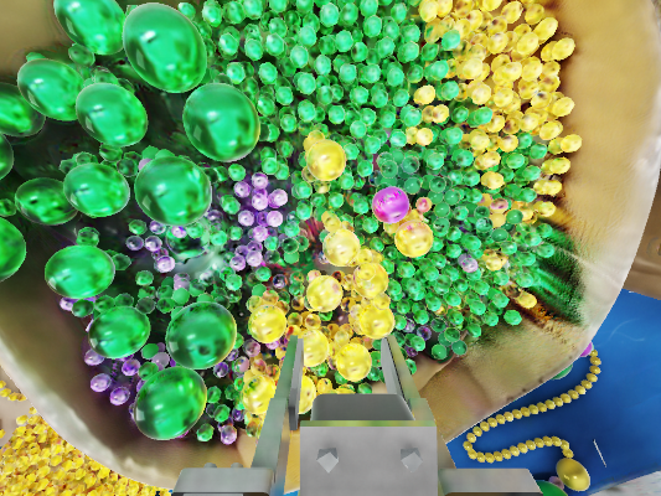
the purple bead near (390, 197) depth estimate (cm)	22.0
the point at (61, 402) distance from viewpoint (cm)	20.9
estimated depth of the gold bead near (328, 153) (cm)	20.1
shallower of the point at (109, 454) and the point at (509, 339)	point at (109, 454)
the point at (211, 373) observed depth (cm)	27.4
the point at (568, 34) depth estimate (cm)	22.5
depth at the point at (166, 296) (cm)	25.1
